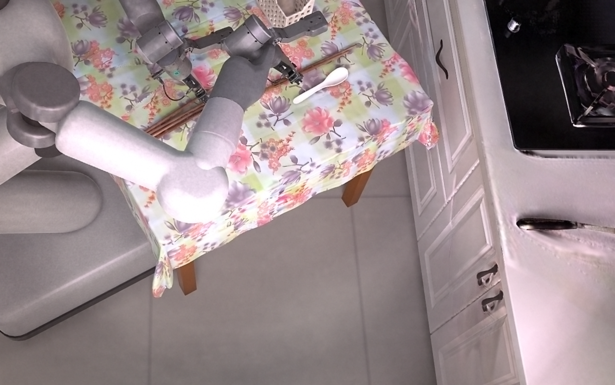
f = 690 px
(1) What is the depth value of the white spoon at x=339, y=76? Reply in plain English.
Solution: The camera is 5.9 ft from the white spoon at x=339, y=76.
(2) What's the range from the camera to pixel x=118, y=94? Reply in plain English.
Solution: Pixel x=118, y=94 sits about 5.6 ft away.
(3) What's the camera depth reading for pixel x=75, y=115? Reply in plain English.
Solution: Looks like 3.8 ft.
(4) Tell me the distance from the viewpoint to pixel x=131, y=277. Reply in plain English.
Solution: 7.0 ft, roughly.
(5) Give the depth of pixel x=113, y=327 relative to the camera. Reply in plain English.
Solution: Pixel x=113, y=327 sits about 7.2 ft away.
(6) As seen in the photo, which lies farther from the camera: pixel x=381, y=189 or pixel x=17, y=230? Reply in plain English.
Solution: Pixel x=381, y=189 sits farther back.
